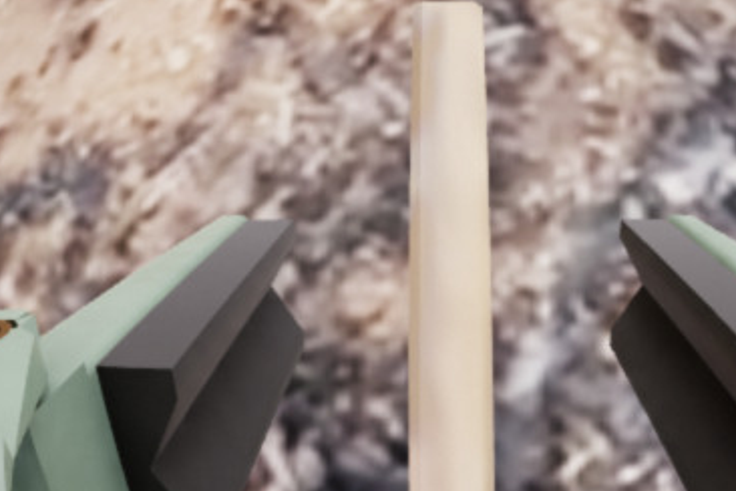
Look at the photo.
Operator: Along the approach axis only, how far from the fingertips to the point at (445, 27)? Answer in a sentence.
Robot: Ignoring sideways offset, the point at (445, 27) is ahead of the fingertips along the gripper's axis by 42 mm.
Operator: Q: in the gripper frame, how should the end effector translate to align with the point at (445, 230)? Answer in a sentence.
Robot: The end effector points straight at the point at (445, 230) after shifting 2 mm to the left and 3 mm up.
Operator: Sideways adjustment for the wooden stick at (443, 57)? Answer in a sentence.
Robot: I need to move sideways to line up with the wooden stick, and the move is 2 mm to the left.
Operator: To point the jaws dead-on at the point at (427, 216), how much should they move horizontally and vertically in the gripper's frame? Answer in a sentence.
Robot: Lining the jaws up with the point at (427, 216) requires a translation of 5 mm to the left and 5 mm up.
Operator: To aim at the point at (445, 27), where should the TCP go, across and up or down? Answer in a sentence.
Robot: To aim the arm at the point at (445, 27), jog it 2 mm to the left and 41 mm up.
